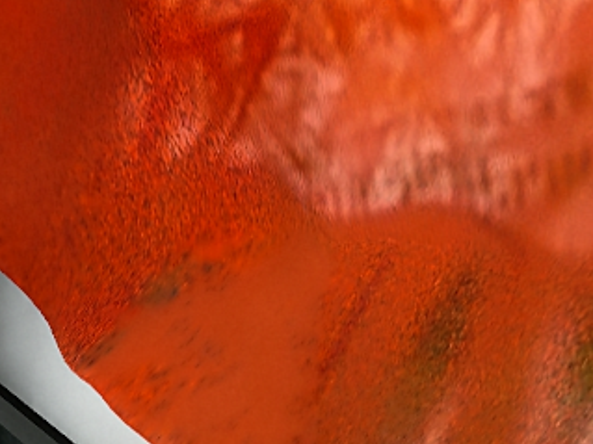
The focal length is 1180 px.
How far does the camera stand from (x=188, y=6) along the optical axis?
0.340m

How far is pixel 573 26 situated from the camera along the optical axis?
26.3 cm

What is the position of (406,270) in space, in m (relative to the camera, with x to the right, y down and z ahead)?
(0.027, 0.012, 0.294)

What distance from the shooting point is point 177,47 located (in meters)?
0.347

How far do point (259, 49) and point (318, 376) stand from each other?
3.82 inches

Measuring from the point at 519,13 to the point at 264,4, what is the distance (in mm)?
78

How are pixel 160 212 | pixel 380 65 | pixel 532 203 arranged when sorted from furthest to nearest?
pixel 160 212 → pixel 380 65 → pixel 532 203

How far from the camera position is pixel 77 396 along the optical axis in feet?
1.412

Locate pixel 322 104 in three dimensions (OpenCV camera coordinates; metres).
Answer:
(0.007, -0.031, 0.314)

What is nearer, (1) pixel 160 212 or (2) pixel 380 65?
(2) pixel 380 65

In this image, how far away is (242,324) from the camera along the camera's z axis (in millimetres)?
297

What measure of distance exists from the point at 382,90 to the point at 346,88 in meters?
0.011

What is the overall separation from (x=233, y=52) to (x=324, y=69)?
0.108ft

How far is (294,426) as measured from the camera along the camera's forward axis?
26.9cm

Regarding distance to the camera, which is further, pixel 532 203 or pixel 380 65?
pixel 380 65

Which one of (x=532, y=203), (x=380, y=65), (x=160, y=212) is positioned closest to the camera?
(x=532, y=203)

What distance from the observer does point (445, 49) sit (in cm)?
28.6

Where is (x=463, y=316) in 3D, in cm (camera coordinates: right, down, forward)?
(3.9, 2.2, 27.3)

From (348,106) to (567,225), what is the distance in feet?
0.227

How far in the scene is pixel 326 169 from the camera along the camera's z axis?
0.319m

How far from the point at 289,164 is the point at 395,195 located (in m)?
0.038

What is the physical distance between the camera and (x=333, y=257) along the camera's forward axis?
0.314 metres
